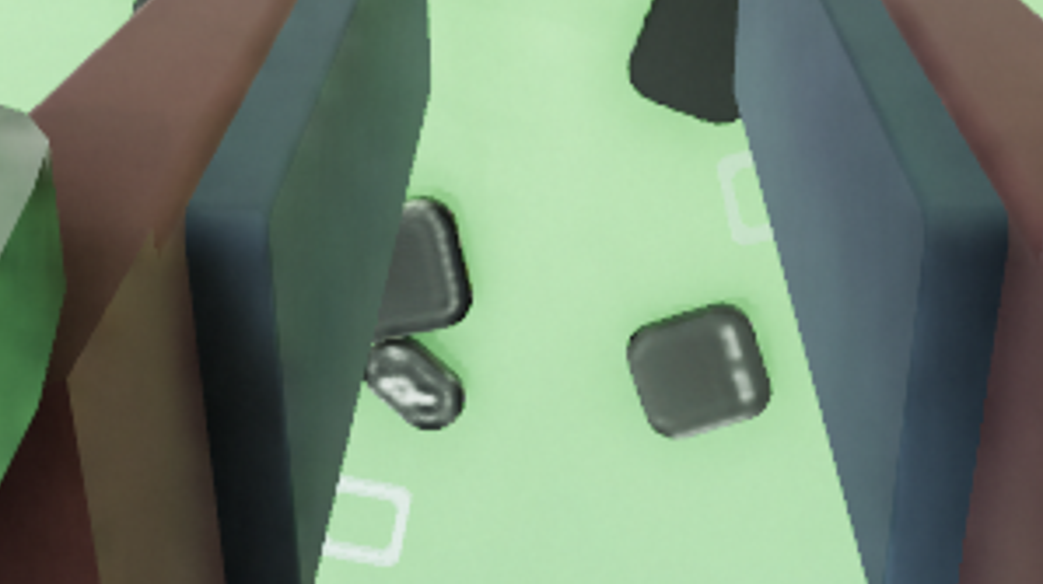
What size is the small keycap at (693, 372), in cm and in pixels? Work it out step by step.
Actual size ≈ 1.5 cm
Endpoints: (637, 389), (758, 353)
Size in the image = √((758 - 637)² + (389 - 353)²) = 126 px
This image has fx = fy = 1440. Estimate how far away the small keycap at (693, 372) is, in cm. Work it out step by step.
Distance from the camera = focal length × actual size / size in the image = 1440 × 1.5 / 126 = 17.1 cm
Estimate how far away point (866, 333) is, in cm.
6.2
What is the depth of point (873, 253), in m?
0.061
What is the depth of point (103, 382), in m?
0.042
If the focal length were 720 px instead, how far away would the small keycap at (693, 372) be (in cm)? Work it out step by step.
Distance from the camera = focal length × actual size / size in the image = 720 × 1.5 / 126 = 8.6 cm
